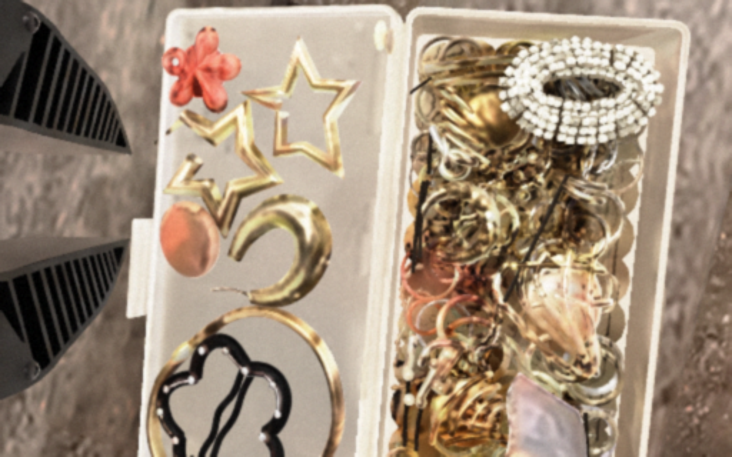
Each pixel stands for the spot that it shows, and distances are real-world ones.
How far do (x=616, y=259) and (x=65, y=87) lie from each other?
0.150 metres

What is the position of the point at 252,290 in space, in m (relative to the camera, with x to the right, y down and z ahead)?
(-0.032, 0.018, 0.211)

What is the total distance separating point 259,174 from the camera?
0.208 metres

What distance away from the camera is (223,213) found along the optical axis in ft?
0.697

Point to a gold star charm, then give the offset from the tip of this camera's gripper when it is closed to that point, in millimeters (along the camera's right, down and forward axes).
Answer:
[283, 147], offset (47, -14, 25)

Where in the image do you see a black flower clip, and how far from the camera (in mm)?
[278, 422], 208 mm

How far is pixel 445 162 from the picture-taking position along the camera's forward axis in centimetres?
20.8

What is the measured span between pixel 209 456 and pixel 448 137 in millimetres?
117

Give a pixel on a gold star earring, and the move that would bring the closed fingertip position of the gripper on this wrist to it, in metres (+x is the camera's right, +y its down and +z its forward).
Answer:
[232, 197], offset (0.032, -0.001, 0.031)

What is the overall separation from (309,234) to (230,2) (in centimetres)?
7.8

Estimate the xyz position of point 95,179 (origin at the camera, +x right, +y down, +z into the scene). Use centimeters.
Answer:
(-8.4, -1.5, 23.1)

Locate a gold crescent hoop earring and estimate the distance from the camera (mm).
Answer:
[309, 216], 201 mm

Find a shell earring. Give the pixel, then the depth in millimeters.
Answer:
(548, 277), 206 millimeters

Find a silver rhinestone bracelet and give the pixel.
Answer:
(582, 120)

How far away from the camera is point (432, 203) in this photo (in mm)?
210

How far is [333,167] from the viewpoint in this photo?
0.200m

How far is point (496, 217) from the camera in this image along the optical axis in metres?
0.207

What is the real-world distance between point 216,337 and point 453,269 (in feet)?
0.235

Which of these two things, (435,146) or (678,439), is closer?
(435,146)

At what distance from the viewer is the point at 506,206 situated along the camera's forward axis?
20.9 centimetres

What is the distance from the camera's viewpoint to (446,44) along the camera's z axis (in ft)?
0.690

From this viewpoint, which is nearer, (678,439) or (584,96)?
(584,96)
